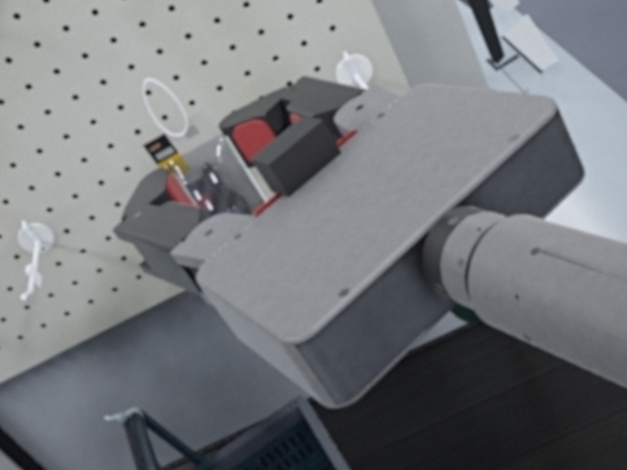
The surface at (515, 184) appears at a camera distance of 38.3 cm.
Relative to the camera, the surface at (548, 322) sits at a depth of 30.0 cm.
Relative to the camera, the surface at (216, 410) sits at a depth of 102.2 cm.
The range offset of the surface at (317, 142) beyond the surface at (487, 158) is 6.8 cm.
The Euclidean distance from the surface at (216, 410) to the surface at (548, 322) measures 77.3 cm.
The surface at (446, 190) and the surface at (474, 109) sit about 6.7 cm from each other.
